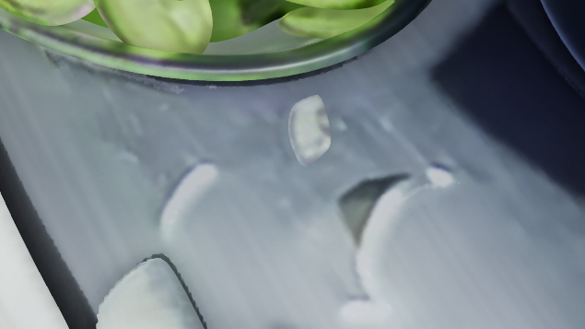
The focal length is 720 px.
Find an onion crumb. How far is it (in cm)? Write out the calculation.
Location: (311, 112)
Edge pixels: (301, 99), (316, 159)
Apparent size = √((316 - 301)² + (159 - 99)²) = 62 px
Real size ≈ 1.6 cm
Depth = focal length × real size / apparent size = 720 × 1.6 / 62 = 18.6 cm
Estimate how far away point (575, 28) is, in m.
0.167
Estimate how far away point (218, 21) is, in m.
0.173
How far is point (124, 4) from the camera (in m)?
0.163
